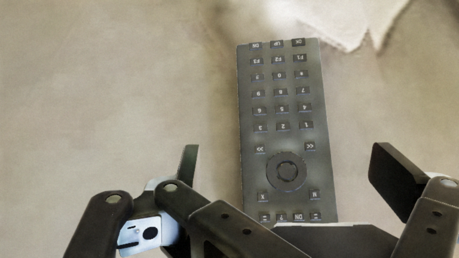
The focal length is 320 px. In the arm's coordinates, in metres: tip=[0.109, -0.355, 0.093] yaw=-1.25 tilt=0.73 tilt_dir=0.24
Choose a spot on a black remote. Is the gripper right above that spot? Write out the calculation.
Black remote: at (293, 134)
Going straight down, the gripper lands at: (272, 158)
Offset right in the picture: about 0.013 m
Offset up in the picture: about 0.015 m
Picture right, in the arm's axes = (cos(yaw), sin(yaw)) = (cos(-1.25), sin(-1.25)) = (0.315, -0.949)
Picture up, in the arm's axes = (-sin(yaw), cos(yaw)) = (0.949, 0.315)
Move = offset right * picture right + offset up * picture up = 0.013 * (0.315, -0.949) + 0.015 * (0.949, 0.315) = (0.018, -0.008) m
Target = tip + move = (0.109, -0.355) + (0.018, -0.008) = (0.127, -0.363) m
Distance to move = sqrt(0.018^2 + (-0.008)^2) = 0.01970 m
Lined up (within 0.02 m)? 0.01970 < 0.02, so yes
